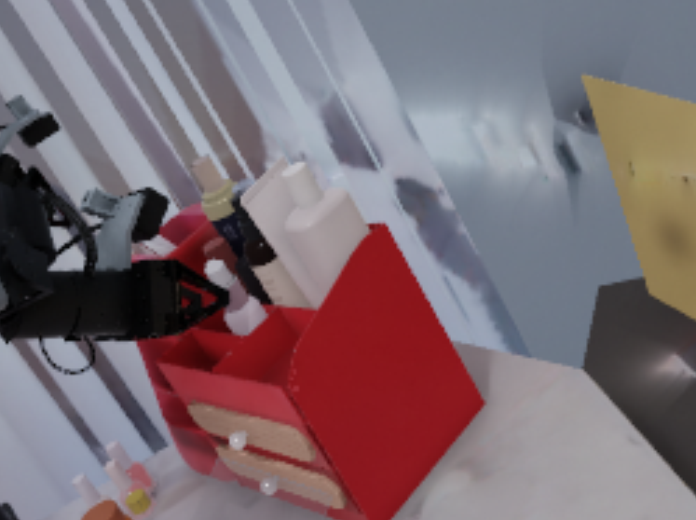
> How far does the camera sit from the white bottle at pixel (331, 239), in m?
approximately 0.883 metres
> Depth estimate for the spot at (12, 194), please. I need it in m.
approximately 0.842 metres
> Where along the depth axis is the spot at (241, 325), counting from the camera, in m?
approximately 0.970 metres
